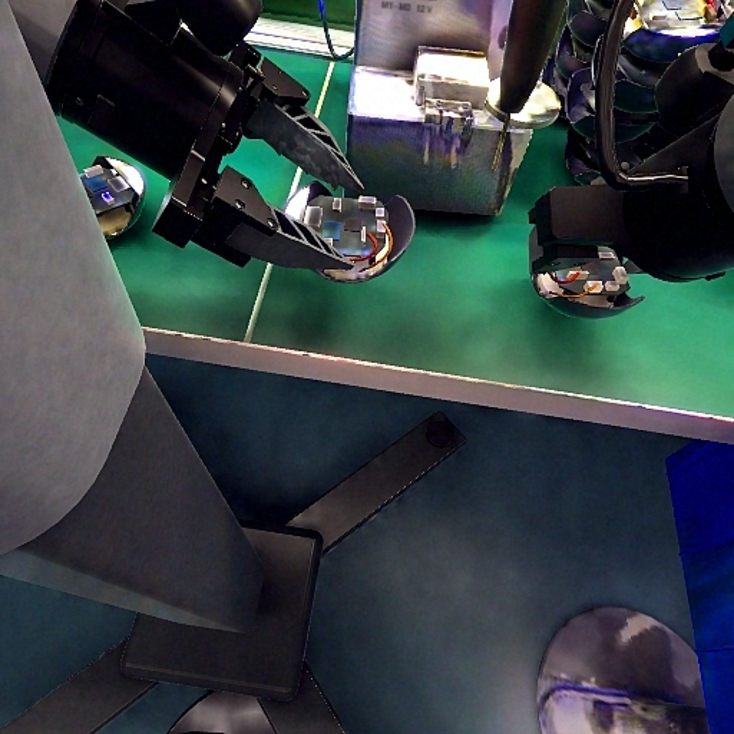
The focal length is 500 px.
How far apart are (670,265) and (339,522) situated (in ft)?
2.580

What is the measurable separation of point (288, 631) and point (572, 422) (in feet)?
2.660

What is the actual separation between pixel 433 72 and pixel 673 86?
0.538 ft

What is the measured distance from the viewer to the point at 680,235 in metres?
0.222

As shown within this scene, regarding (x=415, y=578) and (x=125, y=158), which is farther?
(x=415, y=578)

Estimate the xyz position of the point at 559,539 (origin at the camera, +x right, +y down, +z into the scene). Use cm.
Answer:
(41.5, 37.2, 108.3)

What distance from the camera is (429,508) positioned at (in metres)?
1.095

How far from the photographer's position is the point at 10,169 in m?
0.114

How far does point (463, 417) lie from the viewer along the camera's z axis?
1212 mm

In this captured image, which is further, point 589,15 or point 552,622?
point 552,622

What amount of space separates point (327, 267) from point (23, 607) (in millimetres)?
1031

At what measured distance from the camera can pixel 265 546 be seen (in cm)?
87.0

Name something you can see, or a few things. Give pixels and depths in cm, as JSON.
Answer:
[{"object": "tapered rod", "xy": [538, 32], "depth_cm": 28.2}]

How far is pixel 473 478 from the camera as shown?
1138mm

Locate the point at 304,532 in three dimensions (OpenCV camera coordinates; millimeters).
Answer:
(-110, 293, 889)

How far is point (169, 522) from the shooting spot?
12.61 inches

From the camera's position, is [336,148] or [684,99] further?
[336,148]

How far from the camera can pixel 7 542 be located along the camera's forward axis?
16.9cm
